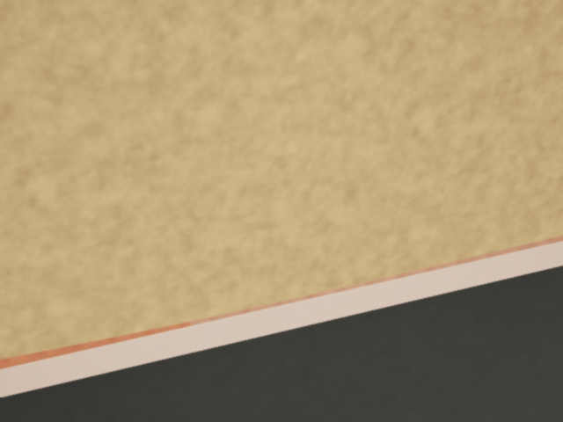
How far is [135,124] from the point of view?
1.383ft

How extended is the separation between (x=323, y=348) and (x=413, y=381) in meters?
0.048

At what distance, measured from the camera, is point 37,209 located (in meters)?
0.426

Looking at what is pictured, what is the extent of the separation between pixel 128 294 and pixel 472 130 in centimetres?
12.8

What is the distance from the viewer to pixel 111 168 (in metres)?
0.427

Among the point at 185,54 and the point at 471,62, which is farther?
the point at 471,62

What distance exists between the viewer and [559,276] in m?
0.533

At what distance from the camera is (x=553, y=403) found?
0.575m

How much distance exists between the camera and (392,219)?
48.3 cm

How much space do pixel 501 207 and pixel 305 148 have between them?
0.291 feet

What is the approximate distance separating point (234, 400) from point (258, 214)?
3.16 inches

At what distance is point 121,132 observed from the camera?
0.421m

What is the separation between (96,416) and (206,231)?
79mm

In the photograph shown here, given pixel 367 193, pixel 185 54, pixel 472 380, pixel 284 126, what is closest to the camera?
pixel 185 54

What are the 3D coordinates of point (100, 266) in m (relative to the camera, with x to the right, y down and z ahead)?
(-0.057, 0.018, 0.447)

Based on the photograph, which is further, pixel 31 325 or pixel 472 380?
pixel 472 380

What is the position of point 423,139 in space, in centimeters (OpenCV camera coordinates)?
(4.7, -2.4, 46.8)

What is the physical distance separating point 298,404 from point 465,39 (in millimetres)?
151

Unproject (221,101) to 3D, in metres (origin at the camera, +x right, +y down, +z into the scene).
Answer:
(-0.018, -0.033, 0.428)

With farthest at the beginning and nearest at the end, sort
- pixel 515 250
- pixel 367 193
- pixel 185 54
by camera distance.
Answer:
pixel 515 250, pixel 367 193, pixel 185 54

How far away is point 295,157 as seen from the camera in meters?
0.451

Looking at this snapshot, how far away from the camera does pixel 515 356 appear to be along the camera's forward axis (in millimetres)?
549

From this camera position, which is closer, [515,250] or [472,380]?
[515,250]
